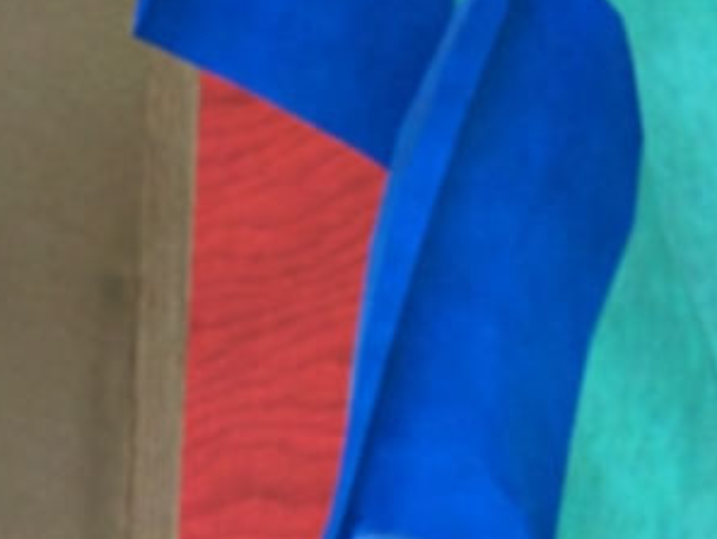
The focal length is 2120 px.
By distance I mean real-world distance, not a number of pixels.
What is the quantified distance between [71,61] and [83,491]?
0.386 feet

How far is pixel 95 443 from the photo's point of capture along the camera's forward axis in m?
0.53

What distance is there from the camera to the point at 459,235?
0.12m

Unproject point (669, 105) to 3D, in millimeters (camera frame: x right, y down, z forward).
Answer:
(26, -14, 179)

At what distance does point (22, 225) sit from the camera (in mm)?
535

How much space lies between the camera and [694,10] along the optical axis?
0.618 ft

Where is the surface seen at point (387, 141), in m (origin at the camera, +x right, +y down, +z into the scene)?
(0.002, -0.009, 0.144)

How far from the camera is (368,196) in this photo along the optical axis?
1.167 feet

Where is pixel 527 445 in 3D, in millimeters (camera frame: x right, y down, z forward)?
(9, 10, 121)

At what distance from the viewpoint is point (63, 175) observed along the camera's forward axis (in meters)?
0.55

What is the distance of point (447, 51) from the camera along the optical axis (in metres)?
0.12

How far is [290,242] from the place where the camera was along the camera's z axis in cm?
36.7

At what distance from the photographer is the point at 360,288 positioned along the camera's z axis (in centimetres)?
35.0
